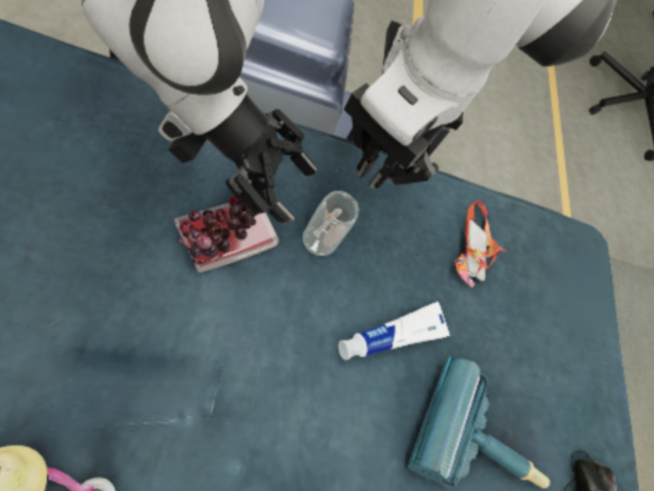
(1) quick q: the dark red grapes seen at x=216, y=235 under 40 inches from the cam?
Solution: Yes.
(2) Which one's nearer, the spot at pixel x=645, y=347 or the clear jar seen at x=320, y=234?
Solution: The clear jar seen at x=320, y=234.
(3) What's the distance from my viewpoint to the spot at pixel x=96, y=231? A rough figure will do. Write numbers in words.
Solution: Twenty-eight inches.
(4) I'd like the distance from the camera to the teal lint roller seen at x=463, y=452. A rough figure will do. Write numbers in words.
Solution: Twenty-eight inches.
